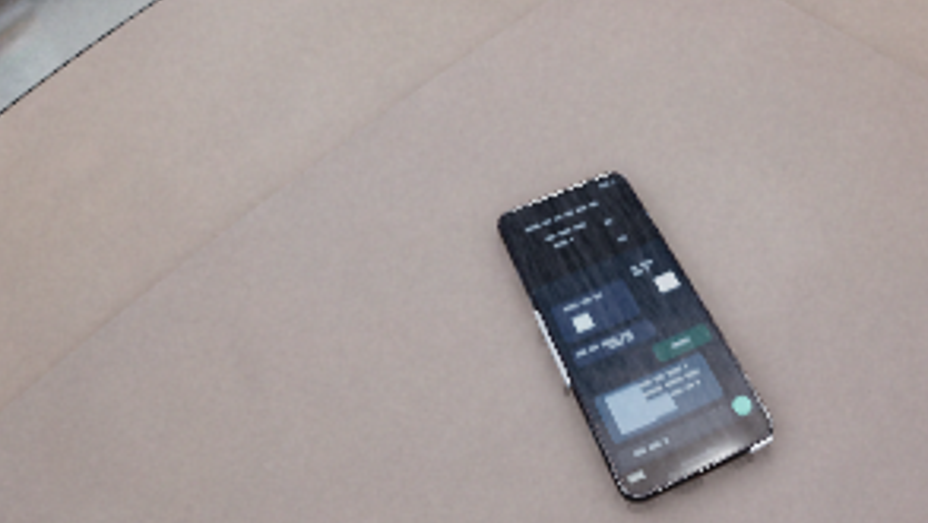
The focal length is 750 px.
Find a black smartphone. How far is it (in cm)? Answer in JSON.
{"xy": [666, 362], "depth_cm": 33.7}
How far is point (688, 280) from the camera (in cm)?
36.1
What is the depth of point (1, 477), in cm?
35.1
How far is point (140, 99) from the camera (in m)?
0.552
